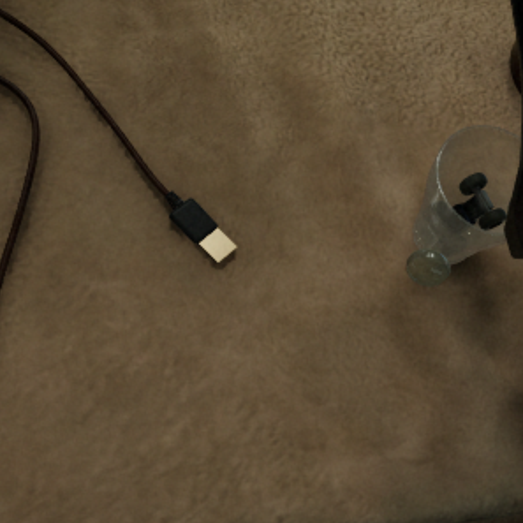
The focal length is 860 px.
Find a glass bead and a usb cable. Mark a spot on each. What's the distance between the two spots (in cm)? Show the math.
Glass bead: at (434, 261), depth ≈ 38.5 cm
Usb cable: at (185, 215), depth ≈ 37.4 cm
Gap in the image plane ≈ 11.1 cm
Depth gap = 38.5 - 37.4 = 1.1 cm
Straight-line distance = √(gap in the image plane² + depth gap²) = √(11.1² + 1.1²) = 11.2 cm
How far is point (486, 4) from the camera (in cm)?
47.5
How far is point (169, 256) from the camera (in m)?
0.373
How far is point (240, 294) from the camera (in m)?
0.376
